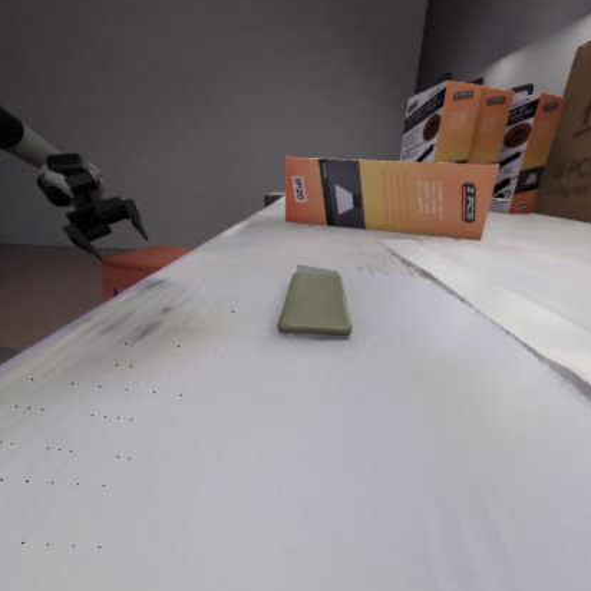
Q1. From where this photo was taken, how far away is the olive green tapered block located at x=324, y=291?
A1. approximately 0.098 m

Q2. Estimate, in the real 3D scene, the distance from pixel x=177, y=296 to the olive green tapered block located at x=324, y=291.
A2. approximately 0.051 m

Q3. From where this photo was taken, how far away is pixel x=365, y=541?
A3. approximately 0.035 m

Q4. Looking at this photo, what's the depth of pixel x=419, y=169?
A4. approximately 0.213 m

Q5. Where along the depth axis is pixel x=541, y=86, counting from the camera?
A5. approximately 0.970 m

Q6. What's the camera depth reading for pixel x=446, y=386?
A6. approximately 0.060 m

